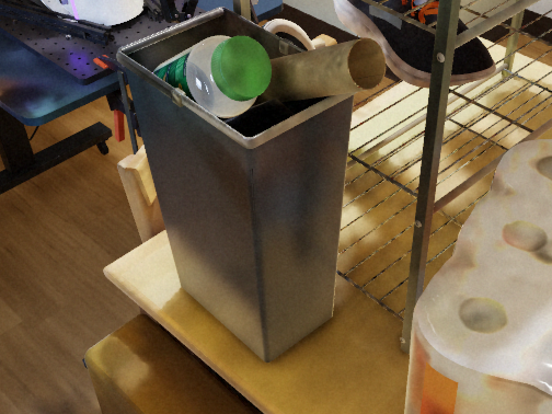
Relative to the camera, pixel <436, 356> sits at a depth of 0.58 m.
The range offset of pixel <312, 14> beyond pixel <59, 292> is 0.89 m.
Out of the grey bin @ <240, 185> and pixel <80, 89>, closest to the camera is the grey bin @ <240, 185>.
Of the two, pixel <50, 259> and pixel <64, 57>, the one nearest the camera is pixel <64, 57>.
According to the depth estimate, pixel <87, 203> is 2.35 m from the camera.
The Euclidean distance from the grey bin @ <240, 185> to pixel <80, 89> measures 0.67 m.
